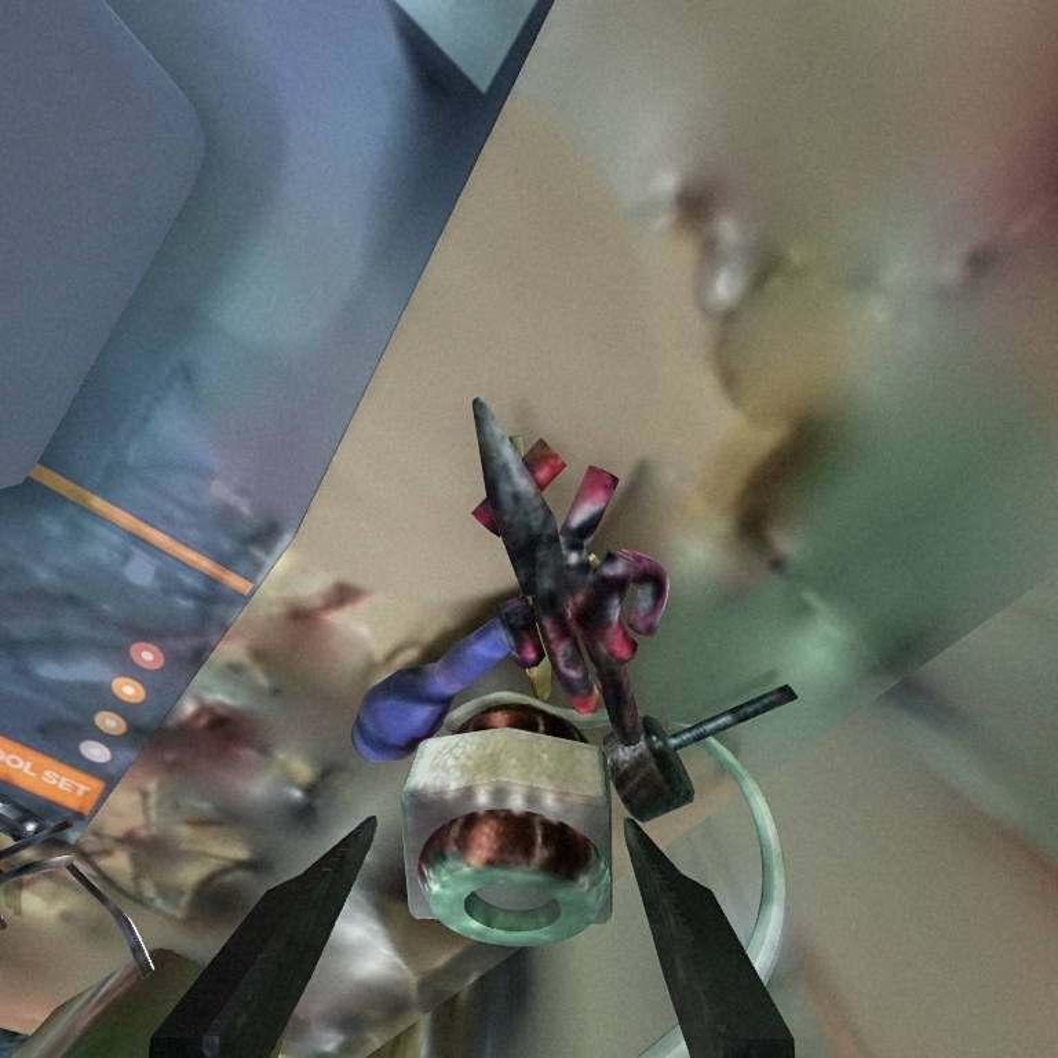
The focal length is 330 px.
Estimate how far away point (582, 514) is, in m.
0.121
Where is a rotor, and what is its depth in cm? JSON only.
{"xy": [657, 788], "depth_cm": 14.1}
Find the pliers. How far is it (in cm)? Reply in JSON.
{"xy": [522, 507], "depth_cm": 9.9}
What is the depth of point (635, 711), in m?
0.147
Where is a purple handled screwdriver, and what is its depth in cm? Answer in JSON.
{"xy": [402, 693], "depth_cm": 14.1}
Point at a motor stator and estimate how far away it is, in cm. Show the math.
Location: (514, 820)
Edges: (401, 820), (611, 817)
Span in pixels = sqrt((611 - 401)^2 + (820 - 817)^2) = 210 px
Physical span: about 7.1 cm
Depth = focal length * physical span / span in pixels = 330 * 7.1 / 210 = 11.2 cm
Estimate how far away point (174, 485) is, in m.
0.132
